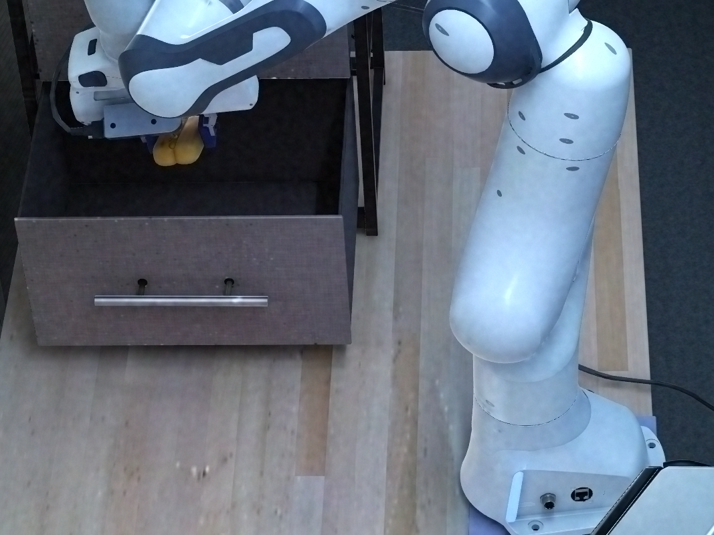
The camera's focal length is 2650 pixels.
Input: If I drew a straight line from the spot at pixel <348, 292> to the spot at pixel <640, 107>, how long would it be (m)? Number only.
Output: 1.69
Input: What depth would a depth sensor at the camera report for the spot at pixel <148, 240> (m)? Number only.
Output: 2.93
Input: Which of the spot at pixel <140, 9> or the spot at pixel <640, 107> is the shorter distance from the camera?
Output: spot at pixel <140, 9>
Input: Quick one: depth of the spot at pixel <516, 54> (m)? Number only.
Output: 2.39
